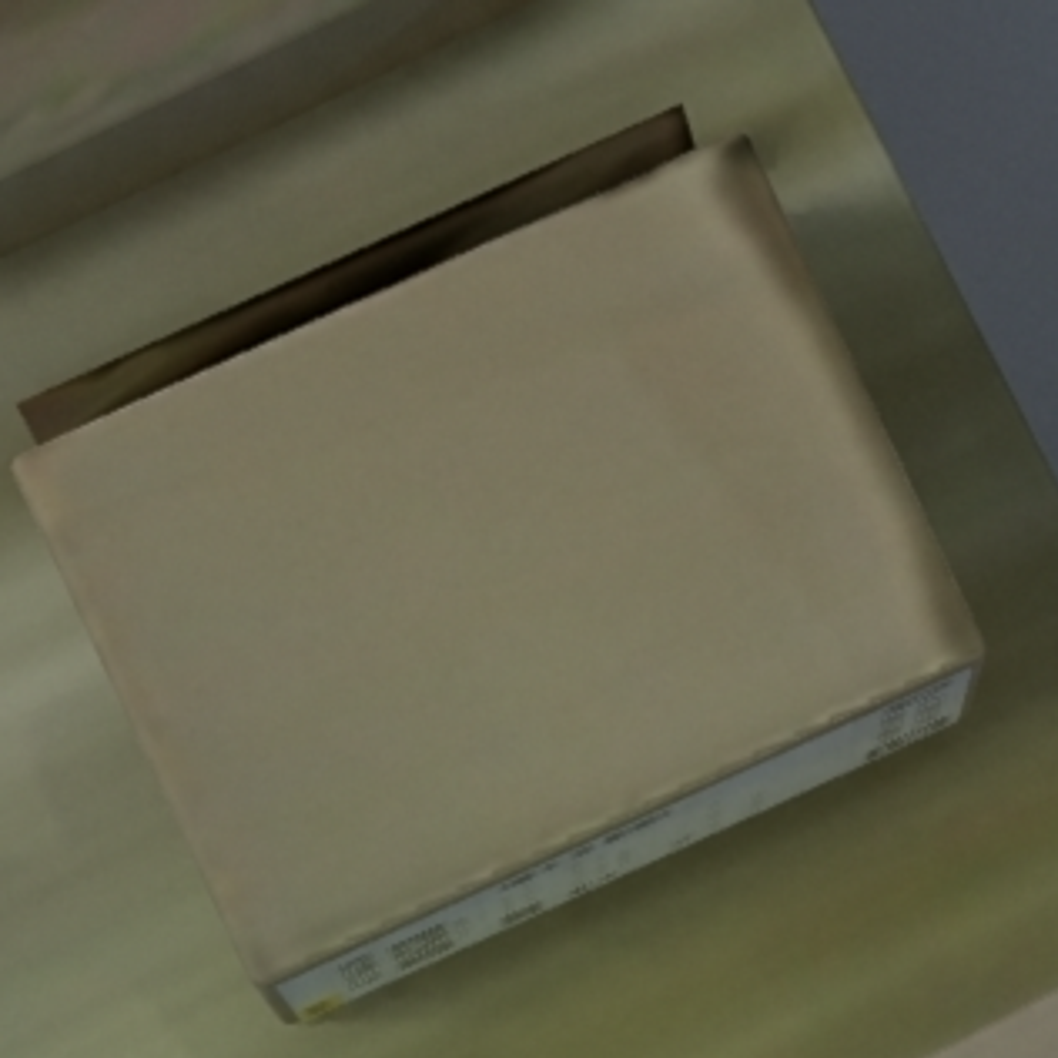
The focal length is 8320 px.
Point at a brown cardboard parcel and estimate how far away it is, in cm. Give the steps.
Position in the image: (443, 647)
Opposite edges: (131, 725), (865, 388)
Size in the image = sqrt((865 - 131)^2 + (725 - 388)^2) = 808 px
True size: about 11.7 cm
Depth = focal length * true size / size in the image = 8320 * 11.7 / 808 = 120.5 cm
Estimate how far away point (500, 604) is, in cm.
120.3
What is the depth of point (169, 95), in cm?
122.5
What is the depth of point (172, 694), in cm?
119.9
